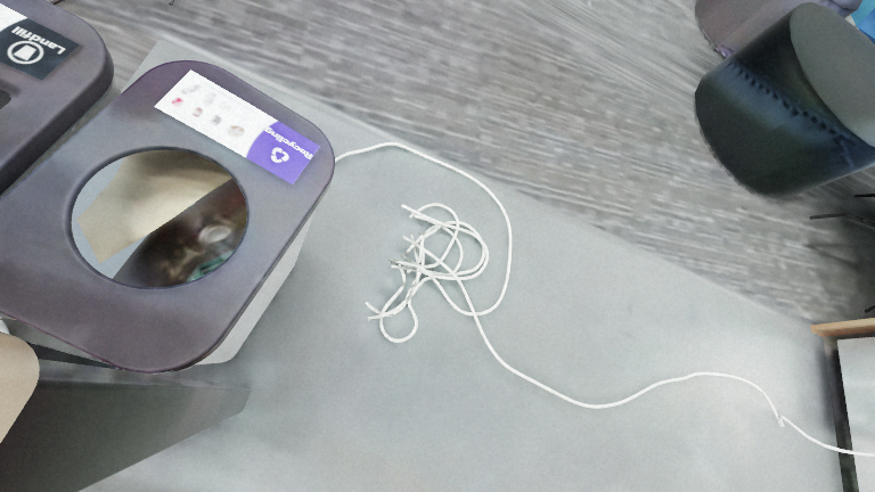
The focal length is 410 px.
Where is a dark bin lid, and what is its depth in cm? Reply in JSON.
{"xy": [215, 300], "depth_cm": 50.5}
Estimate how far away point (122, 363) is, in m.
0.452
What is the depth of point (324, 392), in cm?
100.9
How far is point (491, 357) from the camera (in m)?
1.184
